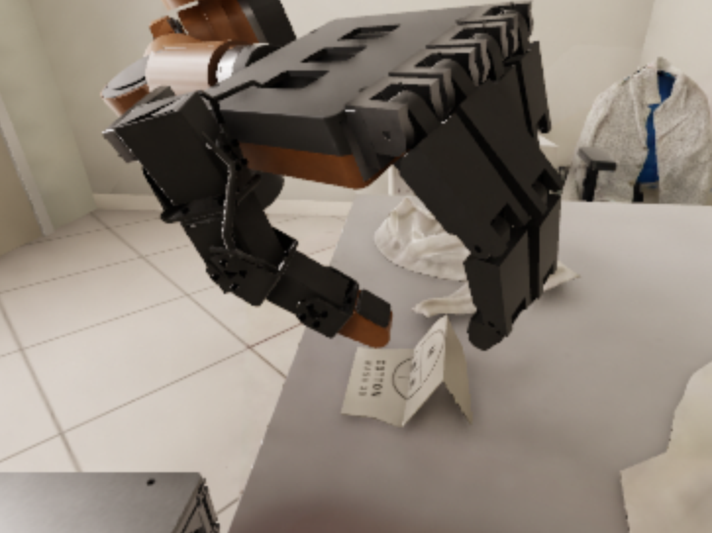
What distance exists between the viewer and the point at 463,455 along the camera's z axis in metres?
0.226

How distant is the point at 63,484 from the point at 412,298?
54.6cm

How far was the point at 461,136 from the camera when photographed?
161 millimetres

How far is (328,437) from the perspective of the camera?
249 millimetres

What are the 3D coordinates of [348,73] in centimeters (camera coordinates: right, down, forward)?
(0.1, -8.7, 20.0)

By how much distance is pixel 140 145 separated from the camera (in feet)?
0.674

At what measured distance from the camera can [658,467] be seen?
0.198 meters

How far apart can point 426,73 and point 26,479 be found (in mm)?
740

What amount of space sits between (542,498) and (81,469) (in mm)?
1259

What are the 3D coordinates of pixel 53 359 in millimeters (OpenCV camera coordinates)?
(-914, 305, 1576)

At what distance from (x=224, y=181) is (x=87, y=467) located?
1.222 metres

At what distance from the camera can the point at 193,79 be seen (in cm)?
30.1

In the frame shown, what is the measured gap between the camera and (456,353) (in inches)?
10.60

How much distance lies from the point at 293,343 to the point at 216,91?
53.87 inches

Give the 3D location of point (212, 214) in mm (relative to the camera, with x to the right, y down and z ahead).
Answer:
(-61, -23, 216)

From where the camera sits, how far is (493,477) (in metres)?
0.212

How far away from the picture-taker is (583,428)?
233 millimetres

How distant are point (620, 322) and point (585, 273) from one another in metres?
0.096
